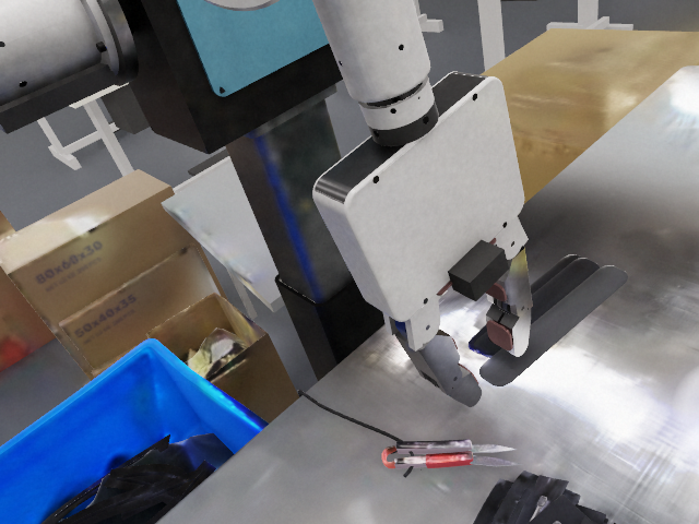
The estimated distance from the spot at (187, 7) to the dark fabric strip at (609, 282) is 0.555 m.
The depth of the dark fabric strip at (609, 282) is 0.630 m.
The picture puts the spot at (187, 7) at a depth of 0.587 m.
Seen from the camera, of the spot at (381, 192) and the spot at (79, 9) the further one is the spot at (79, 9).
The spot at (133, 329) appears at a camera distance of 1.956 m.
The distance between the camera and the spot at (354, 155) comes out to 0.372 m.
